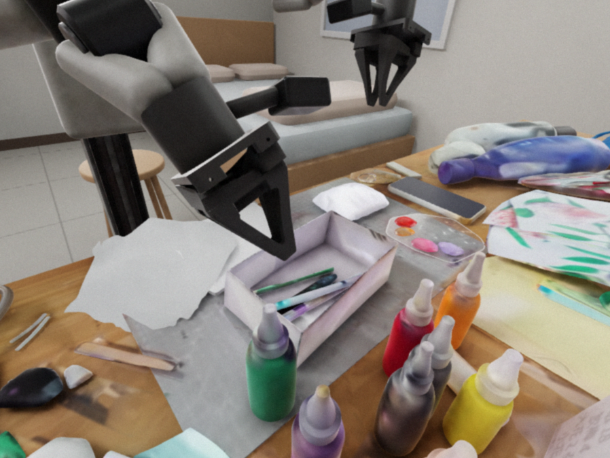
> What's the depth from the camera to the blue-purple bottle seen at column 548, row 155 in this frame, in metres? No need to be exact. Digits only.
0.62
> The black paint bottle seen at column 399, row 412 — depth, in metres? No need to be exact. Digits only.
0.21
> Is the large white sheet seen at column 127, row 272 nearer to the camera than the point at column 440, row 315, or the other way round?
point at column 440, row 315
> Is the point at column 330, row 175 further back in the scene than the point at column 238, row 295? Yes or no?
yes
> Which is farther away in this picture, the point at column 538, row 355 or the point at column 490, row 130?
point at column 490, row 130
